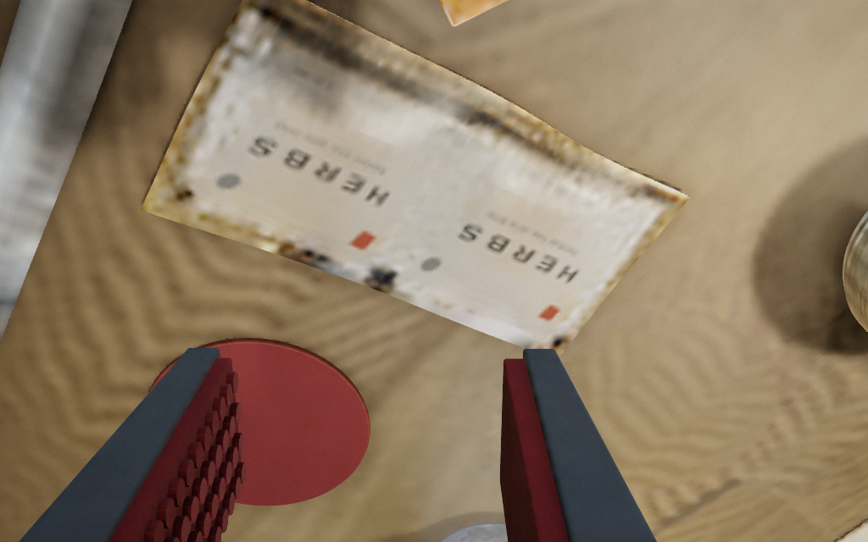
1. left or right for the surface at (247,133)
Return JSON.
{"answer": "left"}
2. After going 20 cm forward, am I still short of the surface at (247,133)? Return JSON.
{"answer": false}
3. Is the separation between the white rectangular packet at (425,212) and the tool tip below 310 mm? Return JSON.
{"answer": true}
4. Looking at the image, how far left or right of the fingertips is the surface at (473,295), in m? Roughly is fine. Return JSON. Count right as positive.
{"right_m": 0.02}
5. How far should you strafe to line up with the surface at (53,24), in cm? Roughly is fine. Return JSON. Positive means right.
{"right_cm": -10}
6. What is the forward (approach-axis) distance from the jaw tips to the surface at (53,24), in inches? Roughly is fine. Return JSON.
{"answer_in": 5}
